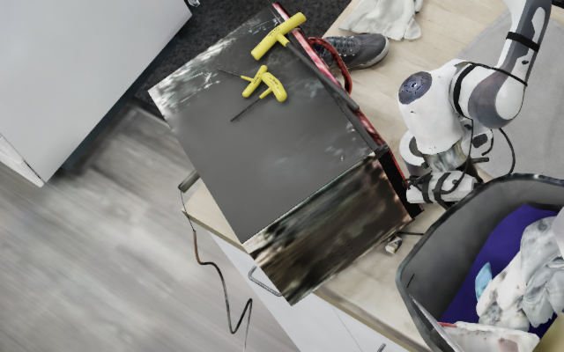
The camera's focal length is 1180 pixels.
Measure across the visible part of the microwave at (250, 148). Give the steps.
Physical span ≈ 53.8 cm
Endpoints: (192, 59), (333, 276)
Span in pixels = sqrt((333 - 192)^2 + (276 - 59)^2) = 259 px
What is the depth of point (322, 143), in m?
2.21
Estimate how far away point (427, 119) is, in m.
2.08
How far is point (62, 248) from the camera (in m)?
3.81
